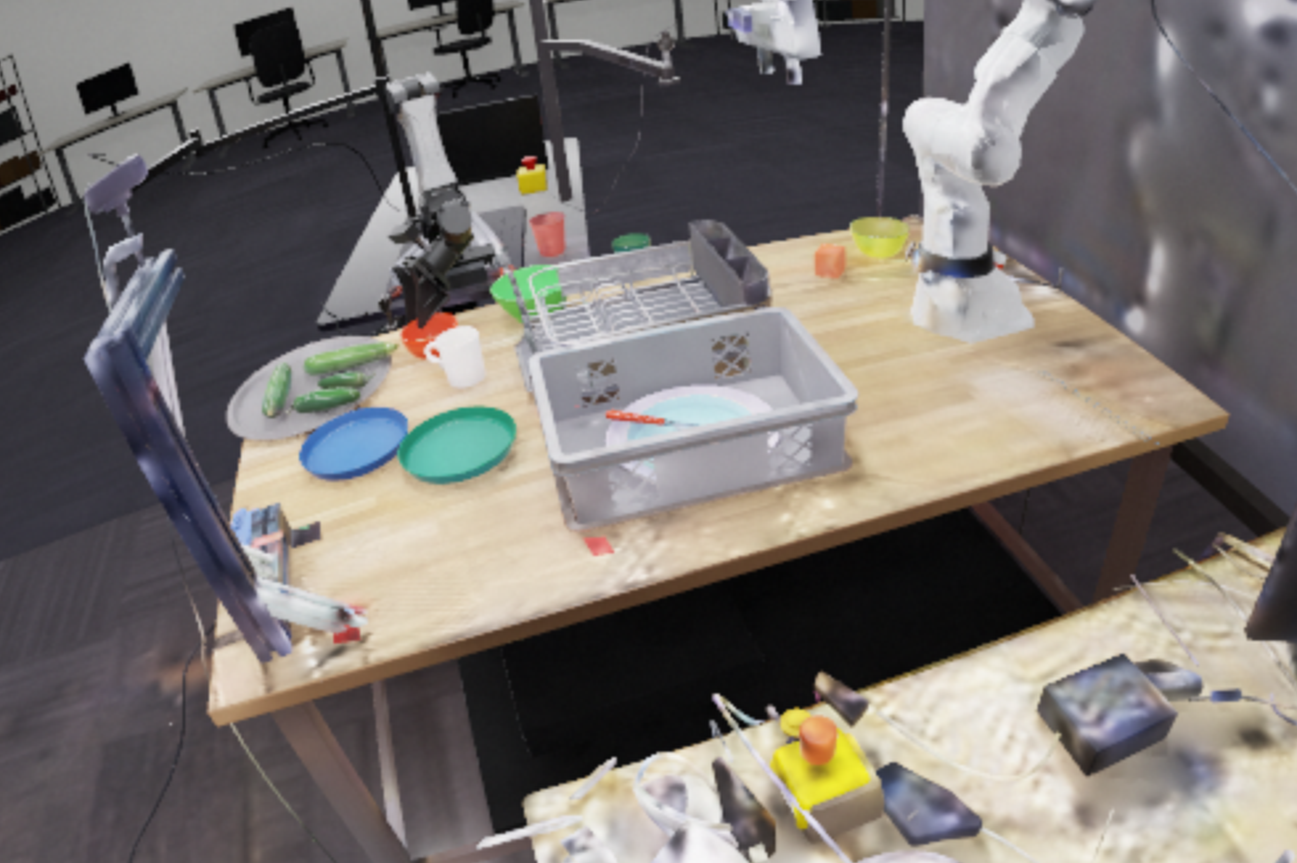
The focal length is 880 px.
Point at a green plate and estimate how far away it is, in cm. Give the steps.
Position in the image: (443, 448)
Opposite edges: (400, 464), (515, 425)
Span in the image = √((515 − 400)² + (464 − 425)²) = 121 px
Real span ≈ 18.6 cm
Depth = focal length × real span / span in the image = 880 × 18.6 / 121 = 135.3 cm
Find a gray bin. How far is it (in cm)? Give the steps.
Position in the image: (803, 422)
Opposite edges: (545, 445), (846, 376)
Span in the image = √((846 − 545)² + (445 − 376)²) = 309 px
Real span ≈ 39.8 cm
Depth = focal length × real span / span in the image = 880 × 39.8 / 309 = 113.3 cm
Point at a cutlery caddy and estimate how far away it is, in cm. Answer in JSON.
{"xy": [745, 268], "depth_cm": 137.9}
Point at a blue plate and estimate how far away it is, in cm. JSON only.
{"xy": [342, 446], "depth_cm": 133.7}
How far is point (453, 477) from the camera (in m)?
1.215
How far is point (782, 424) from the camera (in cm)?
109.2
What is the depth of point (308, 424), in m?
1.388
